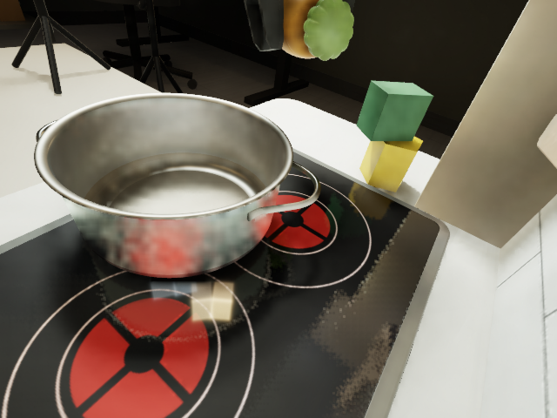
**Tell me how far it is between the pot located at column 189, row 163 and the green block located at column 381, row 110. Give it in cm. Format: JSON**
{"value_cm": 14.7}

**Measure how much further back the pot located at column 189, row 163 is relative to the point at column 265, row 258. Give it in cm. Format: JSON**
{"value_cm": 5.4}

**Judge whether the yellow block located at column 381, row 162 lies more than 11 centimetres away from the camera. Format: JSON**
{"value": true}

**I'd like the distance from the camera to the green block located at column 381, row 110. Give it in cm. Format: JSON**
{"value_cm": 20.5}

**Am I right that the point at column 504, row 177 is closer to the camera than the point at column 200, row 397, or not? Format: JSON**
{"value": false}

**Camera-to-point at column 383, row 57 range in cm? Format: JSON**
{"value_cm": 185.8}

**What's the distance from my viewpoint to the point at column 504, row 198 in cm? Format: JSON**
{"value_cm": 19.3}

